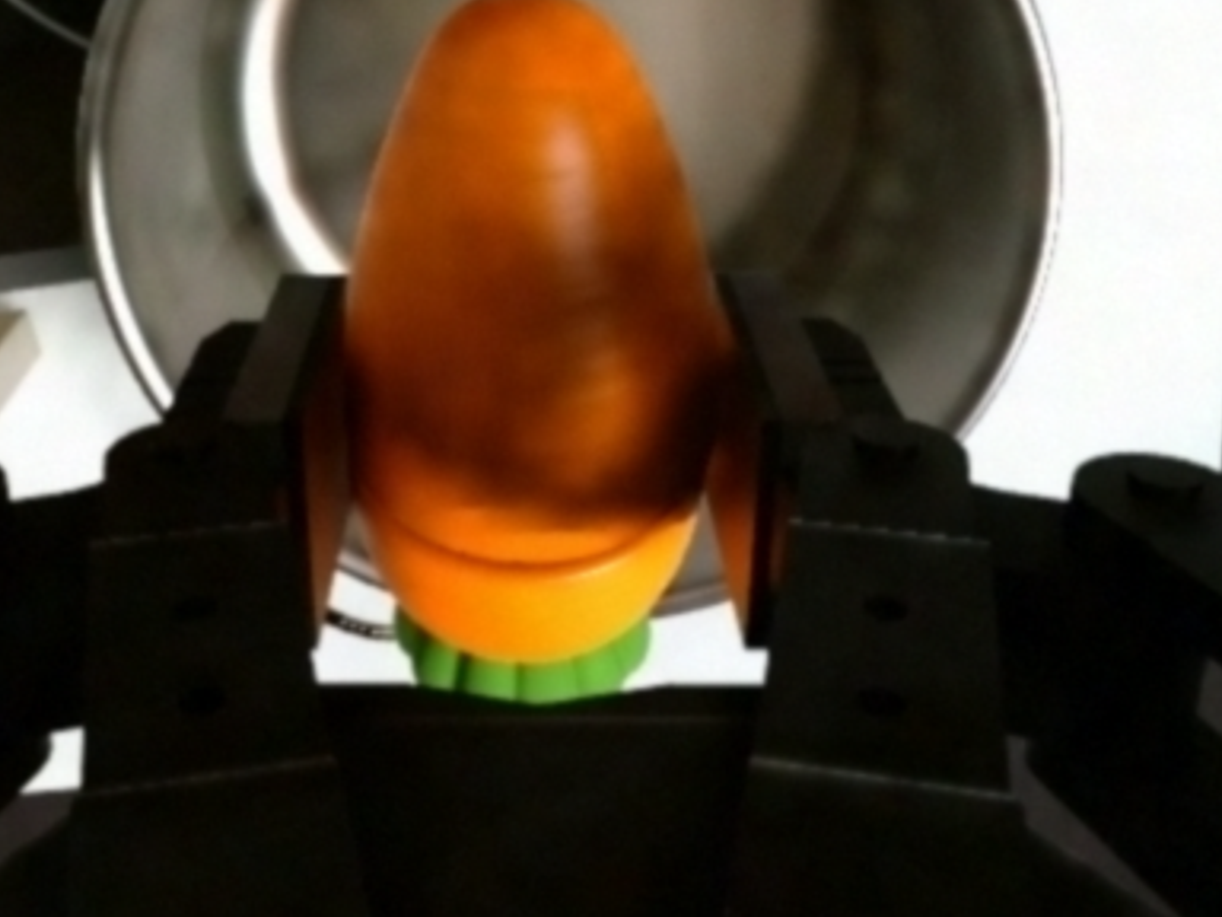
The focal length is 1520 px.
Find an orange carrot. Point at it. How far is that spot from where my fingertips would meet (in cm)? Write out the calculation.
Where the fingertips would meet: pixel (530, 383), depth ~ 15.4 cm
Orange carrot: pixel (498, 396), depth ~ 12.6 cm
Ahead = object depth - fingertip depth = 12.6 - 15.4 = -2.8 cm
Right of the fingertips ~ -0.4 cm
Down from the fingertips ~ 0.2 cm
Straight-line distance = sqrt(ahead**2 + right**2 + down**2) = sqrt((-2.8)**2 + (-0.4)**2 + 0.2**2) = 2.8 cm
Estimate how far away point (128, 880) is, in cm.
6.3
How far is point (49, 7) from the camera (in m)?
0.232
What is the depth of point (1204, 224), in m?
0.240
